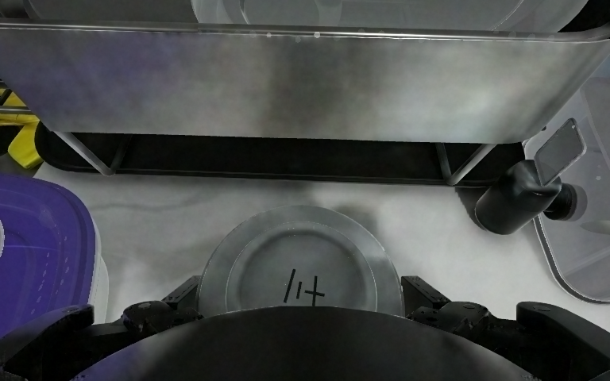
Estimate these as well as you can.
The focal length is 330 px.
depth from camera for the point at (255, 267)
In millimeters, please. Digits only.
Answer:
120
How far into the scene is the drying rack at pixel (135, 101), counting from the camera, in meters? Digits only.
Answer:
0.165
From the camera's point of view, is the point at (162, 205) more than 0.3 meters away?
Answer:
No
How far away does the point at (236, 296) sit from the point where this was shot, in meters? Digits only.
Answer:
0.112
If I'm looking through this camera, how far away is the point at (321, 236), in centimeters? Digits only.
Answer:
12.6
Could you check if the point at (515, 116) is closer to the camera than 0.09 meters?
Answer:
No
